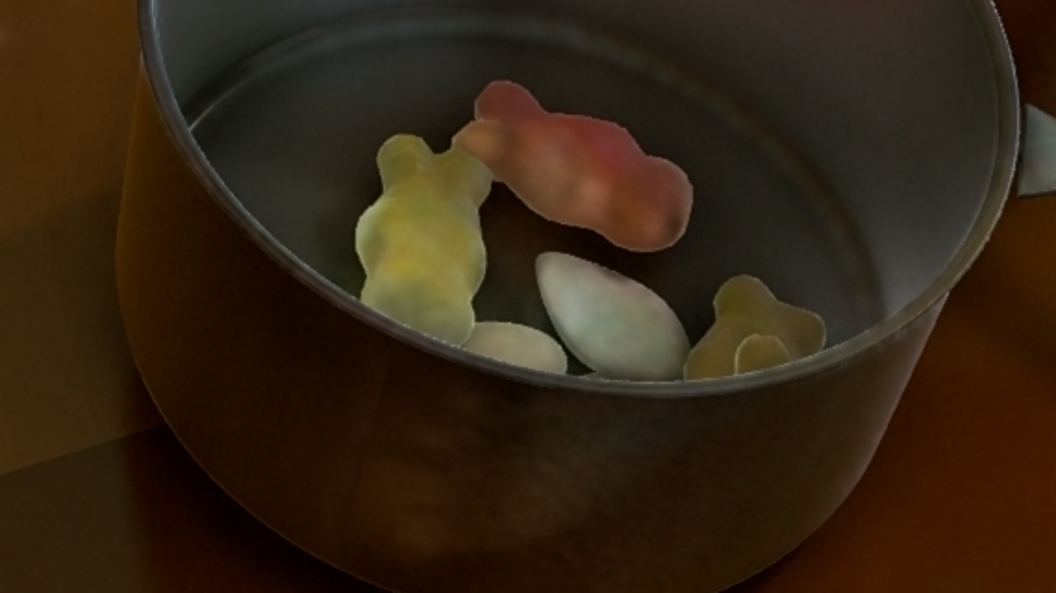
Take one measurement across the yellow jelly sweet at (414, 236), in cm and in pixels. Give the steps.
Actual size ≈ 1.3 cm
Edge pixels: (357, 225), (485, 251)
Apparent size = √((485 − 357)² + (251 − 225)²) = 131 px
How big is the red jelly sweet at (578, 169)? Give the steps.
Actual size ≈ 2.4 cm
Edge pixels: (467, 126), (688, 213)
Apparent size = √((688 − 467)² + (213 − 126)²) = 238 px
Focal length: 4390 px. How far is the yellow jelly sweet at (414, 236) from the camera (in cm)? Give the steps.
Distance = focal length × actual size / apparent size = 4390 × 1.3 / 131 = 43.6 cm
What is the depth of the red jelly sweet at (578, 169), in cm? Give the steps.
Distance = focal length × actual size / apparent size = 4390 × 2.4 / 238 = 44.3 cm
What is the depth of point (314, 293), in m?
0.390
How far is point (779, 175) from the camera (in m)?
0.462
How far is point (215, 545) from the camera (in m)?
0.428
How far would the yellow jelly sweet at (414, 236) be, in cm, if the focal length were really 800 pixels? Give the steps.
Distance = focal length × actual size / apparent size = 800 × 1.3 / 131 = 7.9 cm
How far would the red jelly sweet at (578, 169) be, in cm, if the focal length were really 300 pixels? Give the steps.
Distance = focal length × actual size / apparent size = 300 × 2.4 / 238 = 3.0 cm
